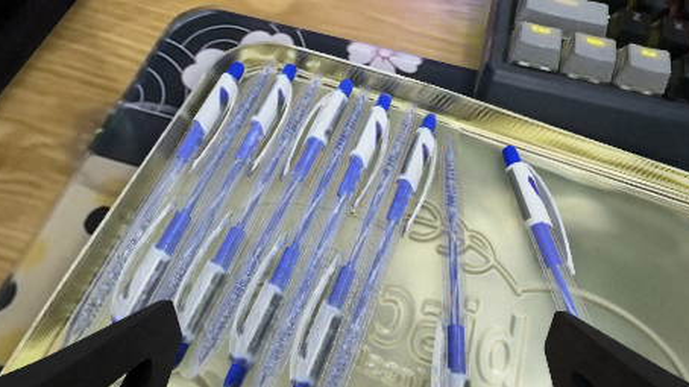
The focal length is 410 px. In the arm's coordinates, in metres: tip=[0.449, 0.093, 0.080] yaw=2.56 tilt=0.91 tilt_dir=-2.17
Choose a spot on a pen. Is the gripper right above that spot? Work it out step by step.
Pen: pixel (563, 287)
Going straight down, the gripper lands at: (360, 339)
Offset right in the image: about 0.077 m
Offset up in the image: about 0.022 m
Image right, in the arm's axes = (cos(yaw), sin(yaw)) = (cos(2.56), sin(2.56)) = (-0.836, 0.549)
Image up, in the arm's axes = (-sin(yaw), cos(yaw)) = (-0.549, -0.836)
Move = offset right * image right + offset up * image up = 0.077 * (-0.836, 0.549) + 0.022 * (-0.549, -0.836) = (-0.076, 0.024) m
Goal = tip + move = (0.449, 0.093) + (-0.076, 0.024) = (0.373, 0.117) m
Distance to move = sqrt((-0.076)^2 + 0.024^2) = 0.080 m
Lined up (within 0.02 m)? 0.080 >= 0.02, so no
